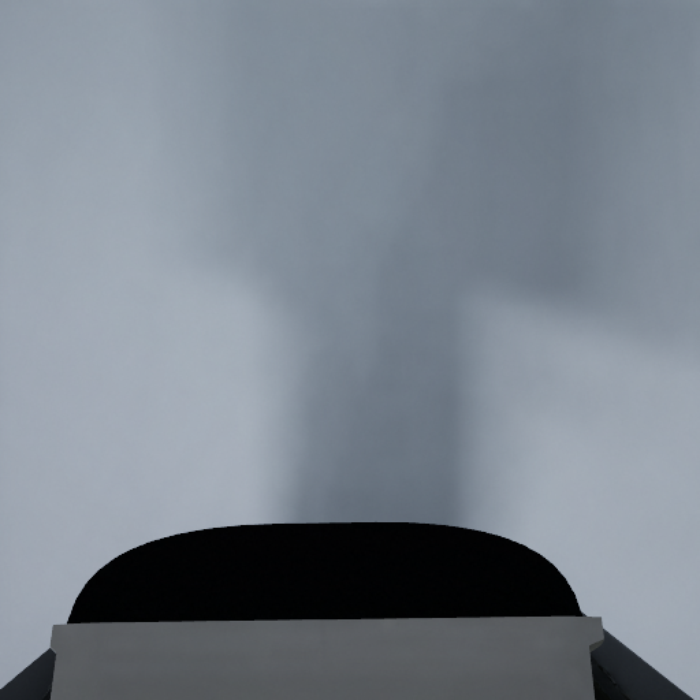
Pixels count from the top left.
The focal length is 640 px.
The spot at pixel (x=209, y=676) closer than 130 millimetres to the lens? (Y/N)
Y.

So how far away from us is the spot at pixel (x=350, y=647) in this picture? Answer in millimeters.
62

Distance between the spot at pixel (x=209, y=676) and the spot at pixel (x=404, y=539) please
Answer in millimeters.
24

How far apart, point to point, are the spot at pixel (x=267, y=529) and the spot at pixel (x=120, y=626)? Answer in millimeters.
19

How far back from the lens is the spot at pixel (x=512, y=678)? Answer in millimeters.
60

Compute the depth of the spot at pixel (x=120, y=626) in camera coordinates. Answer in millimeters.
63

